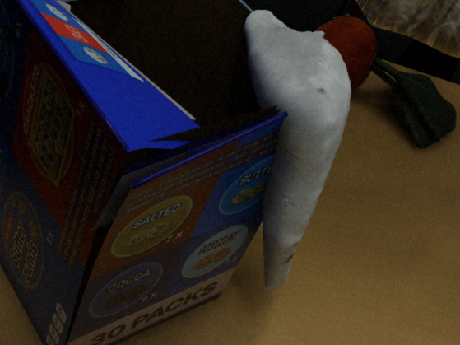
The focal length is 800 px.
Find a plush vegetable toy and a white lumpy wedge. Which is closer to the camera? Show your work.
Plush vegetable toy: at (415, 94), depth ≈ 87.8 cm
White lumpy wedge: at (311, 133), depth ≈ 48.4 cm
Compare the depths: 48.4 < 87.8
Closer: white lumpy wedge
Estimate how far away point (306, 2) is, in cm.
248.5
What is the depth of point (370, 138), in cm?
86.7
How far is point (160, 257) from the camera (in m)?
0.544
